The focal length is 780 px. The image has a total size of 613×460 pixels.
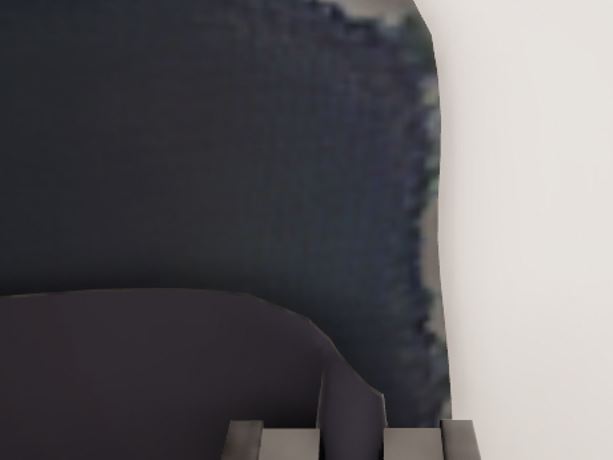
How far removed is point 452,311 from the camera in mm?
167

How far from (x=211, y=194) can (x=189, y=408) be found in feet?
0.131

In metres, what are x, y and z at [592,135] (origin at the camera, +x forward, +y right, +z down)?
(0.158, 0.059, -0.020)

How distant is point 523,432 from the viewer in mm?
171

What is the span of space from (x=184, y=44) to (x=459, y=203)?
0.065 metres

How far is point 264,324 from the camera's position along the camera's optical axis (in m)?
0.115

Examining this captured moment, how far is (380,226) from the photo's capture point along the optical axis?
14.7 cm

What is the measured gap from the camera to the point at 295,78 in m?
0.141

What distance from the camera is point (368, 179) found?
14.5 cm

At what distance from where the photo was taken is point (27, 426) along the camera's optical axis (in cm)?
13.0

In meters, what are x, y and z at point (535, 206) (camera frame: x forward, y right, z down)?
(0.162, 0.048, -0.005)

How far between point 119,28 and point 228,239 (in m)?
0.042

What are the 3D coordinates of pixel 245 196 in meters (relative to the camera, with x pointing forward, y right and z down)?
(0.145, -0.011, -0.006)

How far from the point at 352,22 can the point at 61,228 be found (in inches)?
2.55

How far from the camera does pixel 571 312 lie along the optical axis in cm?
16.5

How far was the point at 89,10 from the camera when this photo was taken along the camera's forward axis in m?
0.137
